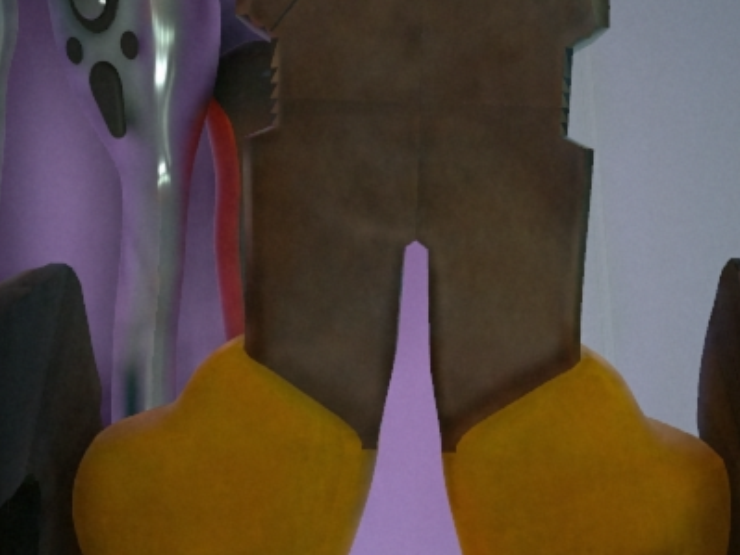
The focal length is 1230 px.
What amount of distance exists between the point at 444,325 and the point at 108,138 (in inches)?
4.99

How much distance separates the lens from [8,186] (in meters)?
0.21

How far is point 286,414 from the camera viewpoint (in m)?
0.08

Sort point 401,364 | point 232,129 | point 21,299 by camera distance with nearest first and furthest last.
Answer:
point 21,299 → point 232,129 → point 401,364

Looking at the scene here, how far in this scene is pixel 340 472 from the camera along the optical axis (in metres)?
0.08

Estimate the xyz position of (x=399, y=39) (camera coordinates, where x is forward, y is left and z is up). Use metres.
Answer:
(0.082, -0.002, 0.016)

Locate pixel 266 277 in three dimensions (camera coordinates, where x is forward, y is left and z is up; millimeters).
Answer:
(84, 7, 0)

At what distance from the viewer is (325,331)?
0.275 feet

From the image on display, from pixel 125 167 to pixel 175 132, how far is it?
0.01m

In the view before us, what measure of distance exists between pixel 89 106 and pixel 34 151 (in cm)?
1.8

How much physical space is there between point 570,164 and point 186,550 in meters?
0.04

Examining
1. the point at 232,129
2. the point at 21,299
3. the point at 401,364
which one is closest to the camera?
the point at 21,299

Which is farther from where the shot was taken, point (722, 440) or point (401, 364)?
point (401, 364)

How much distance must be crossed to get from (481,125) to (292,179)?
13 mm

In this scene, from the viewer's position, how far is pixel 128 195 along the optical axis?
20.0 centimetres

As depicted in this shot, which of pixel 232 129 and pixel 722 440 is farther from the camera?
pixel 232 129

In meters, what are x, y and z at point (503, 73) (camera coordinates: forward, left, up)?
(0.082, -0.009, 0.014)

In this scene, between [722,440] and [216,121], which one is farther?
[216,121]

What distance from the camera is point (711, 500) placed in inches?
3.15

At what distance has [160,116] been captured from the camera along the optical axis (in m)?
0.19

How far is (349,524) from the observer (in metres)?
0.08

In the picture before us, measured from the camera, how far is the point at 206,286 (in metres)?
0.22
